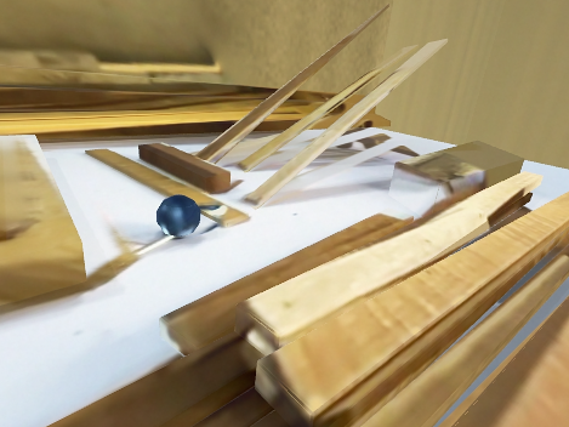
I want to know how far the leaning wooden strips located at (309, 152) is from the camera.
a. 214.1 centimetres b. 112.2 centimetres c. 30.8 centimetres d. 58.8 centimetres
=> c
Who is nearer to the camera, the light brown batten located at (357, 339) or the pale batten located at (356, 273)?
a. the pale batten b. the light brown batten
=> b
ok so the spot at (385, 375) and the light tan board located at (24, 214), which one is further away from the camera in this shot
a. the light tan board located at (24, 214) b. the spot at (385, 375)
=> a
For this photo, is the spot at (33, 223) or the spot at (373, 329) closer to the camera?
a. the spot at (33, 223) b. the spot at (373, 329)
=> b
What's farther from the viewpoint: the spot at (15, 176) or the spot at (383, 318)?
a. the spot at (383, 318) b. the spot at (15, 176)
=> b
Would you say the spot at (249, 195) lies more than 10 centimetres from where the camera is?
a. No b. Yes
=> b
